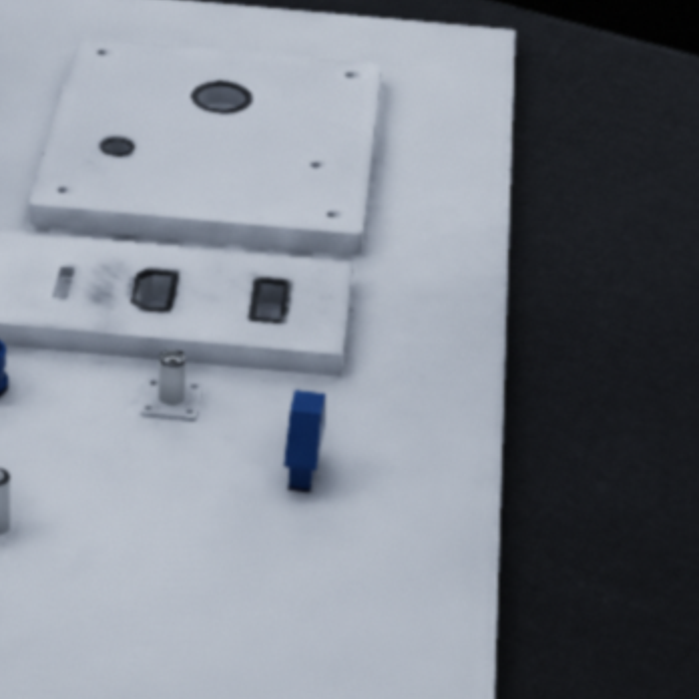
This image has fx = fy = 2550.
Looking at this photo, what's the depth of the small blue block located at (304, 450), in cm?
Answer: 73.9 cm
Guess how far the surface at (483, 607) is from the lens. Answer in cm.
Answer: 71.4 cm
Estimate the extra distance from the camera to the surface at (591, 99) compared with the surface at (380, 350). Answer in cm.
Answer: 14.2 cm
